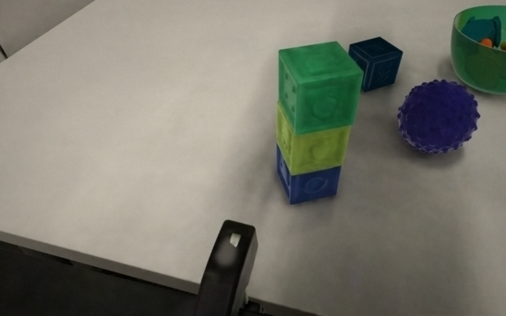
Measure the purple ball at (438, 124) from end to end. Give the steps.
Real size: about 8.0 cm
Opposite edges: (438, 80), (438, 152)
Size in the image = 152 - 80 = 72 px
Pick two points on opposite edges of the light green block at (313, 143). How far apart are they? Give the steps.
Real size: about 7.3 cm
Opposite edges: (276, 136), (345, 150)
Size in the image = sqrt((345 - 276)^2 + (150 - 136)^2) = 70 px
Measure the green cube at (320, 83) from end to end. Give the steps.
Real size: about 7.4 cm
Opposite edges: (314, 44), (327, 129)
Size in the image = sqrt((327 - 314)^2 + (129 - 44)^2) = 86 px
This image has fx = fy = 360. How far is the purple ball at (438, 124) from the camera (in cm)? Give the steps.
Depth = focal length * real size / size in the image = 360 * 8.0 / 72 = 40.0 cm
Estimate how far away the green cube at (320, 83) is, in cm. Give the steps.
Depth = focal length * real size / size in the image = 360 * 7.4 / 86 = 31.0 cm
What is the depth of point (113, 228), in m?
0.38
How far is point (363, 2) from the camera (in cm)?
76.4
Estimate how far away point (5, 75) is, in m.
0.61
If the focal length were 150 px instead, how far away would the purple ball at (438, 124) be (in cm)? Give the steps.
Depth = focal length * real size / size in the image = 150 * 8.0 / 72 = 16.7 cm
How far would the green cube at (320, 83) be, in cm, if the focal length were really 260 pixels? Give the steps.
Depth = focal length * real size / size in the image = 260 * 7.4 / 86 = 22.4 cm
